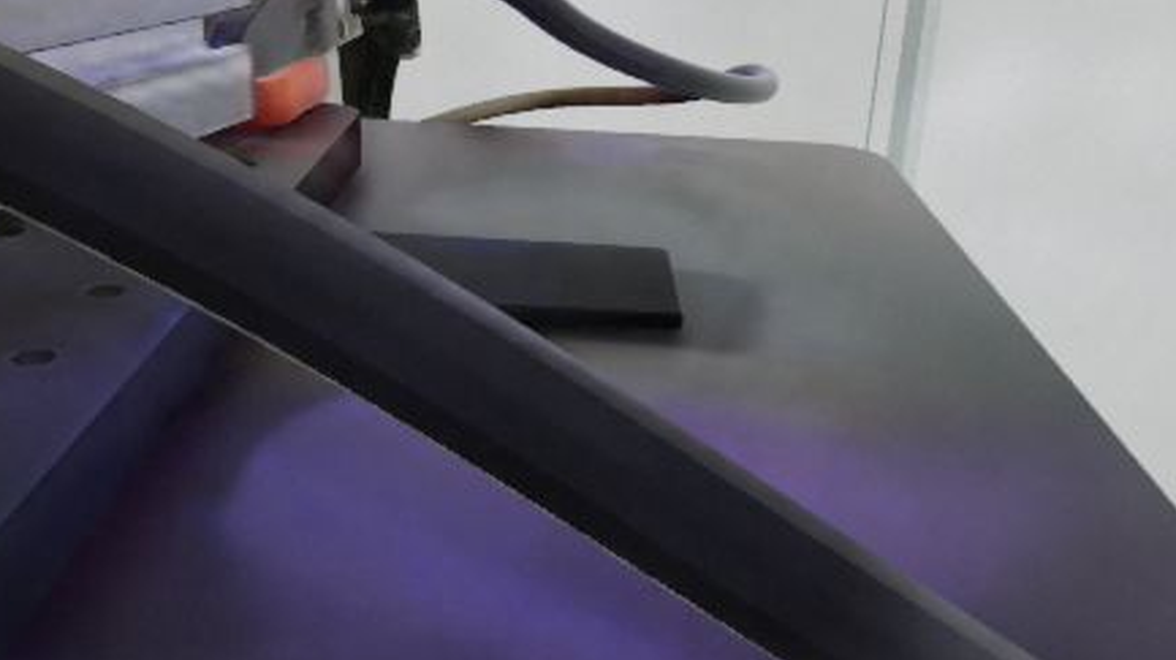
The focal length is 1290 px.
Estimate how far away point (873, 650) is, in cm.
9.5
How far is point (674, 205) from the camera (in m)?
0.30
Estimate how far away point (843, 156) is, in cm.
36.0
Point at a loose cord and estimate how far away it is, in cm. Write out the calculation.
Pixel: (514, 430)
Opposite edges: (553, 518), (628, 391)
Size in pixels = √((628 − 553)² + (518 − 391)²) = 147 px
Actual size ≈ 1.1 cm
Distance from the camera = focal length × actual size / size in pixels = 1290 × 1.1 / 147 = 9.7 cm
